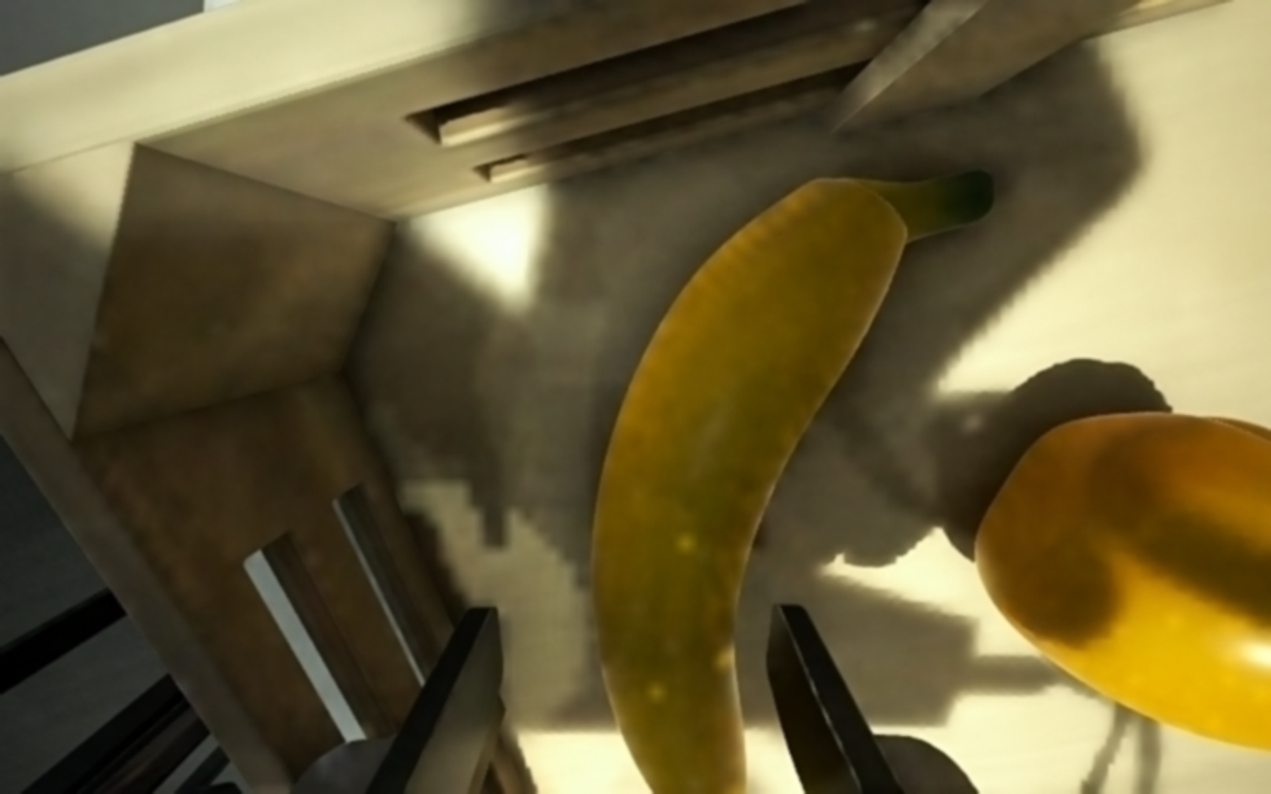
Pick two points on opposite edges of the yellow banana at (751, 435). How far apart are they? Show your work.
Real span ≈ 12.2 cm
Opposite edges: (624, 739), (860, 178)
Span in pixels = √((860 - 624)² + (739 - 178)²) = 609 px
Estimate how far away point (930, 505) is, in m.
0.10
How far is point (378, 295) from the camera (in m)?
0.09
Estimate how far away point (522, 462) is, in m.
0.10
